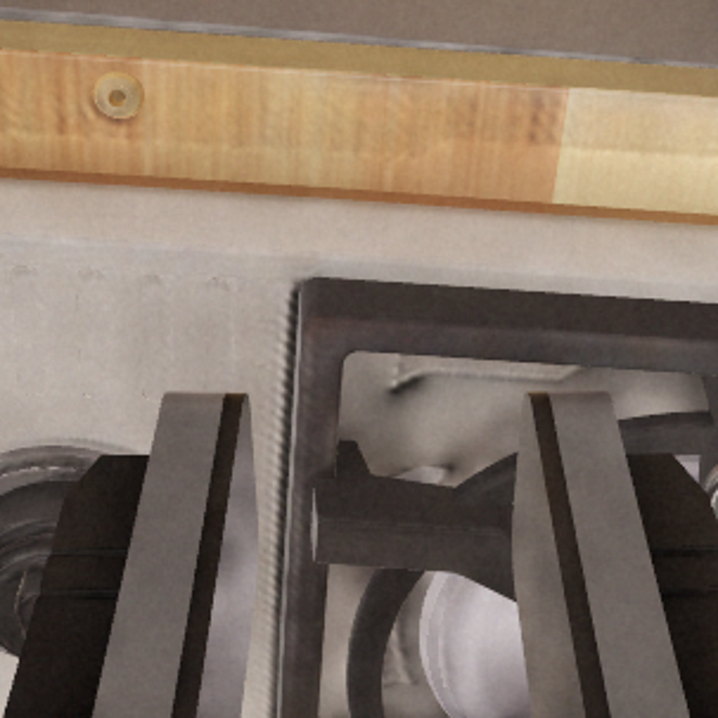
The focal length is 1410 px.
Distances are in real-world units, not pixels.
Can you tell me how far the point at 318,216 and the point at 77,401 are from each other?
1.94 inches

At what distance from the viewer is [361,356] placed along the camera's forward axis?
217 mm

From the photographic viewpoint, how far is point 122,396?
22.2cm

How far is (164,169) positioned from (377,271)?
0.036 meters

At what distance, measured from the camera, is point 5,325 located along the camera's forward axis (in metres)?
0.215

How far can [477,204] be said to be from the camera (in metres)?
0.213

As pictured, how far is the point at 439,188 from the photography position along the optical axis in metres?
0.214

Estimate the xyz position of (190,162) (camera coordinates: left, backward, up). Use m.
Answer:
(0.025, -0.212, 0.030)

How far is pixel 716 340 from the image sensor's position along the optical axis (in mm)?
204

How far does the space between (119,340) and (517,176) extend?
0.215ft

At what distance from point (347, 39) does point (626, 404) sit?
0.072 metres

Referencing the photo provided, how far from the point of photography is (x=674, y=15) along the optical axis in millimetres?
232

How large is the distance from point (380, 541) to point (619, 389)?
0.044 meters

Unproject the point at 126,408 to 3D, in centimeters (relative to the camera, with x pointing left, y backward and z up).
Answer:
(3.7, -22.3, -0.8)

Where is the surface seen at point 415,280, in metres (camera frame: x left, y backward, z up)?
(-0.008, -0.209, 0.012)

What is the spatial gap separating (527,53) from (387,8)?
25 millimetres

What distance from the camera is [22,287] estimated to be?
0.693ft

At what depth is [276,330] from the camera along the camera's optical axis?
0.704 ft
